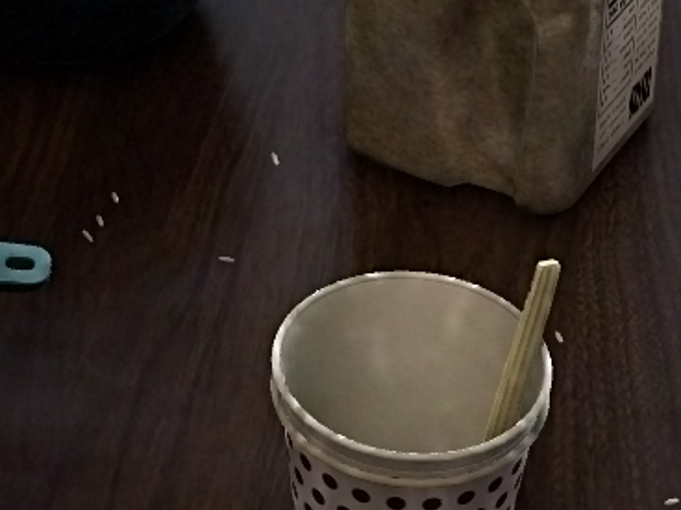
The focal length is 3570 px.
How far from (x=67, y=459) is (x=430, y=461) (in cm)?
21.4

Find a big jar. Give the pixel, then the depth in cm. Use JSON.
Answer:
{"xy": [526, 80], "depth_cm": 136.0}

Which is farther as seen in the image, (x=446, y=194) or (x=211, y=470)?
(x=446, y=194)

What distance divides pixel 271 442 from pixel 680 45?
29.4 centimetres

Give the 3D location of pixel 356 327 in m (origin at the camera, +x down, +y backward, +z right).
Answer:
(0.024, -1.178, 0.005)

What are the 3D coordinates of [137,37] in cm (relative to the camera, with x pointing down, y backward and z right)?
(-8.8, -144.6, -8.2)

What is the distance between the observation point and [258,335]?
1334 mm

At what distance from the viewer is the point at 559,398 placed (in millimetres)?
1310

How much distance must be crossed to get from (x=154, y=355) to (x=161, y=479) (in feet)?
0.22

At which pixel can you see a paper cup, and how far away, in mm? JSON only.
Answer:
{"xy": [374, 352], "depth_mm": 1187}

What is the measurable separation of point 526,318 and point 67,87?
370mm

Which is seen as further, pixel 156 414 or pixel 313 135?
pixel 313 135

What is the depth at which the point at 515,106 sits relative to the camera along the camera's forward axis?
1368 millimetres

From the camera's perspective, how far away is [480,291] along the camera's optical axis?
3.829 ft

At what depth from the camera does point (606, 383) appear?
1.32 m

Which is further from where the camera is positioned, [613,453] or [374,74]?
[374,74]

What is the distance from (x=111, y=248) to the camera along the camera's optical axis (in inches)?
54.02

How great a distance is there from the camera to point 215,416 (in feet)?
4.26

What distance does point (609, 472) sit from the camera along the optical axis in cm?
128.0

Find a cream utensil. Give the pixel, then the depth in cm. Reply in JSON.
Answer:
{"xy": [528, 337], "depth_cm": 113.8}
